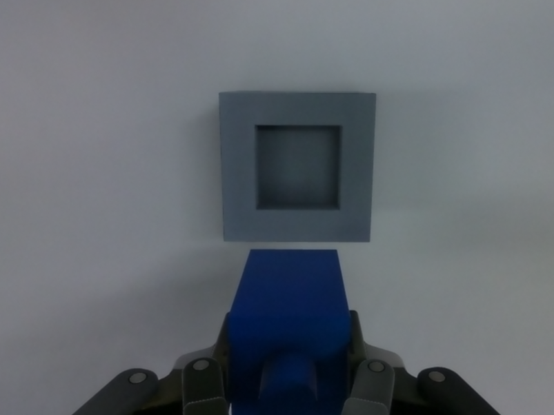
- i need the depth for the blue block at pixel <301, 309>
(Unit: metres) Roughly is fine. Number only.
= 0.17
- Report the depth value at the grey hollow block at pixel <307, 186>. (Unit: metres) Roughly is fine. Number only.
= 0.29
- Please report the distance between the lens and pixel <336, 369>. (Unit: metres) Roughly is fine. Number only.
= 0.17
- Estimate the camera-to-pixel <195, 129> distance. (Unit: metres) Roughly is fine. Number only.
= 0.35
